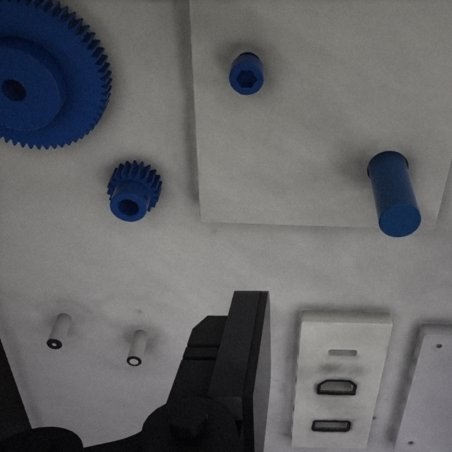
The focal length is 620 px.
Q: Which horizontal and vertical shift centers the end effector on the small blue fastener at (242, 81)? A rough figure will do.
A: Adjust 0.03 meters left and 0.04 meters up.
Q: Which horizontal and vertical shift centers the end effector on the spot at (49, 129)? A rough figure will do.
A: Adjust 0.11 meters left and 0.01 meters up.
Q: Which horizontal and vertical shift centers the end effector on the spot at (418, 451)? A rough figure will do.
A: Adjust 0.06 meters right and 0.21 meters down.
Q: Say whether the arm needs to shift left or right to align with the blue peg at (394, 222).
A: right
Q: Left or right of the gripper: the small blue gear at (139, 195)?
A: Left, that's it.
